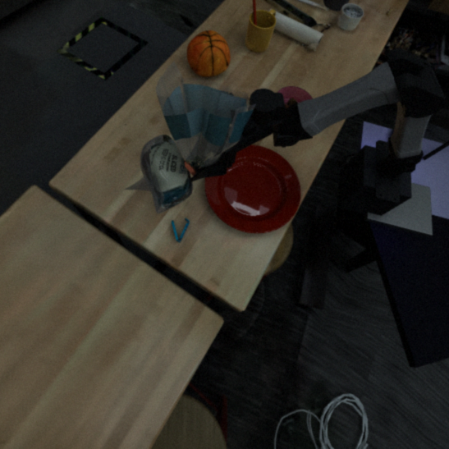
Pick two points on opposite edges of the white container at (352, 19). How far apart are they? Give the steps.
Real size ≈ 7.9 cm
Opposite edges: (339, 12), (359, 22)
Apparent size = √((359 - 339)² + (22 - 12)²) = 22 px
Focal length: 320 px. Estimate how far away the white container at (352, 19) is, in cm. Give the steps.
Depth = focal length × real size / apparent size = 320 × 7.9 / 22 = 114.9 cm
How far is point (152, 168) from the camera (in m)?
0.65
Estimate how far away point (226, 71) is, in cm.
105.3
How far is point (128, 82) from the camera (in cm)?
225.3
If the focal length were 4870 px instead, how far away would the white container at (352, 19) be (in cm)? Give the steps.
Depth = focal length × real size / apparent size = 4870 × 7.9 / 22 = 1748.8 cm
